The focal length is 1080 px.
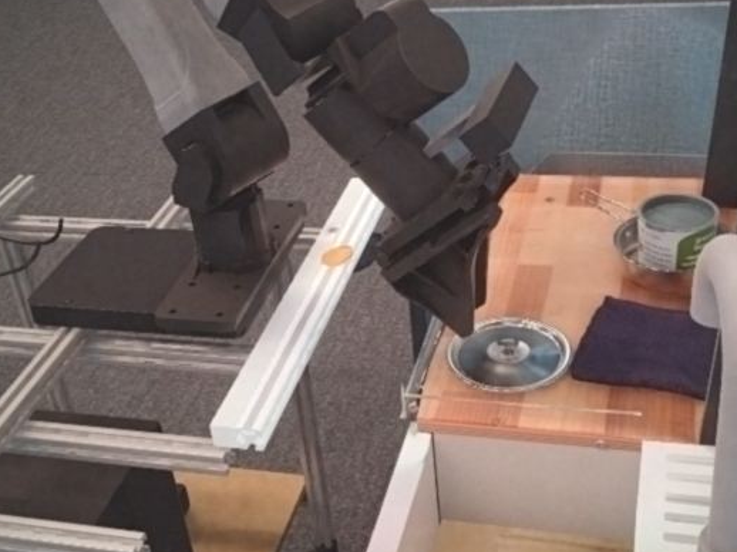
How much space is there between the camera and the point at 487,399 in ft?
2.58

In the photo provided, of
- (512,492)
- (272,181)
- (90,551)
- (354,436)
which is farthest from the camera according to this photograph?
(272,181)

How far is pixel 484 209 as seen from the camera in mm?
735

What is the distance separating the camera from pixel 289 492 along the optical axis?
1.24m

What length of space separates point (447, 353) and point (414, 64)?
249mm

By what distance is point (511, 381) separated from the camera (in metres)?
0.80

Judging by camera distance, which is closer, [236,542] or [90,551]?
[90,551]

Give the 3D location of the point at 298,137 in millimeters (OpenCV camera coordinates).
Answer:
(-162, -319, 2492)

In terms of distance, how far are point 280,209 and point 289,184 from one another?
1311mm

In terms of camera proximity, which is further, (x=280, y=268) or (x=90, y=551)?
(x=280, y=268)

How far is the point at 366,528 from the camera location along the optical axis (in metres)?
1.42

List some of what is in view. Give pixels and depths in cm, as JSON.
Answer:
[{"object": "silver pot lid", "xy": [508, 350], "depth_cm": 81.9}, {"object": "silver metal pot", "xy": [626, 261], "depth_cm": 88.3}]

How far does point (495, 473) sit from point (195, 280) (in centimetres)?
29.6

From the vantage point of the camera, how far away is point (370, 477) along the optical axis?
1497 millimetres

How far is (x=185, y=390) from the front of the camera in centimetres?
170.8

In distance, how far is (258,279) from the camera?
2.916 feet

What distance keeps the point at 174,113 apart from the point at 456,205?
245mm

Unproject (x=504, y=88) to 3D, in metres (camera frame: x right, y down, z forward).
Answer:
(0.090, -0.123, 0.714)
